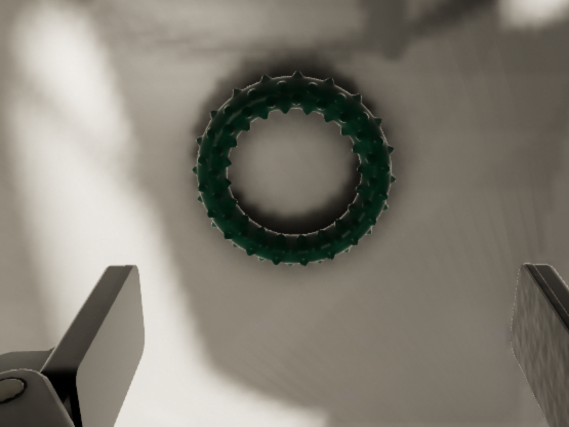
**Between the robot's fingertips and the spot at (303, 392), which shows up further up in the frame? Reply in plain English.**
The robot's fingertips are further up in the frame.

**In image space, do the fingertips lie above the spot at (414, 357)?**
Yes.

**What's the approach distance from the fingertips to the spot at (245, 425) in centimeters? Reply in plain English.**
5.8 centimeters forward.

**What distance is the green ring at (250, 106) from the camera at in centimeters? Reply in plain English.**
Close to 17.7 centimeters.

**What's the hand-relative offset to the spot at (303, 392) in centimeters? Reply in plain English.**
0.6 centimeters to the left, 8.1 centimeters down and 5.8 centimeters forward, relative to the hand.

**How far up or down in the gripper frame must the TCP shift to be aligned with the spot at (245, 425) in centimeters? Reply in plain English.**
Should be 9.7 centimeters down.

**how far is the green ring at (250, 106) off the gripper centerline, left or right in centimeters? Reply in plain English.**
Around 2.1 centimeters to the left.

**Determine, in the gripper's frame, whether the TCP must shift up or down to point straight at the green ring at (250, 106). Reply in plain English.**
In the tool frame, the vertical direction toward the green ring at (250, 106) is up.

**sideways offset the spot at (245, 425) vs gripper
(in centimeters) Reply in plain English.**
Close to 2.8 centimeters to the left.

